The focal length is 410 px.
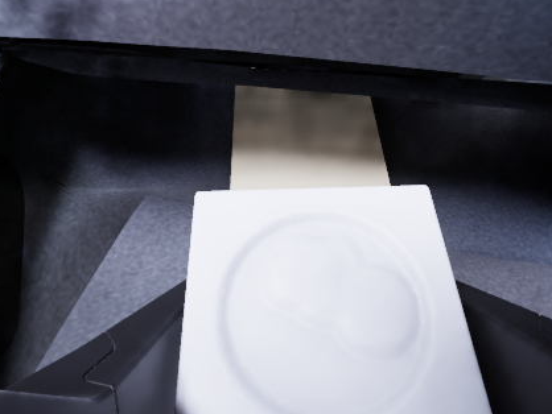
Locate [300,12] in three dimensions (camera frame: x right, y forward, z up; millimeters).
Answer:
(8, 121, 60)

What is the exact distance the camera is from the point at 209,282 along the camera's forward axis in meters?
0.081

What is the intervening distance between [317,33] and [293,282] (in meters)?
0.083

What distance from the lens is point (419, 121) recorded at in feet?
0.829

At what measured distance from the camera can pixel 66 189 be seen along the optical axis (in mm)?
238

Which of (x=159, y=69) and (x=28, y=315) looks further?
(x=28, y=315)

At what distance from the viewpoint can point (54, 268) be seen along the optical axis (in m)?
0.220

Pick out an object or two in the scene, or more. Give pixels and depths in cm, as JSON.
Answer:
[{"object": "small white block", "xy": [281, 388], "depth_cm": 7.4}]

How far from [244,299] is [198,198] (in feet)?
0.080

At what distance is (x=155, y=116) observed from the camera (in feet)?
0.852

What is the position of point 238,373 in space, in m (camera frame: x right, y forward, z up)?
(-0.006, 0.074, -0.029)

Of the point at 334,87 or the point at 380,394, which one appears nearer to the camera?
the point at 380,394

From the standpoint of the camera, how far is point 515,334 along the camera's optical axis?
0.227ft

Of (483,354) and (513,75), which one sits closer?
(483,354)

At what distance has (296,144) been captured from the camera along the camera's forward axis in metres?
0.229

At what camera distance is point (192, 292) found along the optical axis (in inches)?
3.17

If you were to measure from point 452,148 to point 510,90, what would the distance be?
0.327 ft

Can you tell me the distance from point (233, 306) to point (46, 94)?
0.745 ft
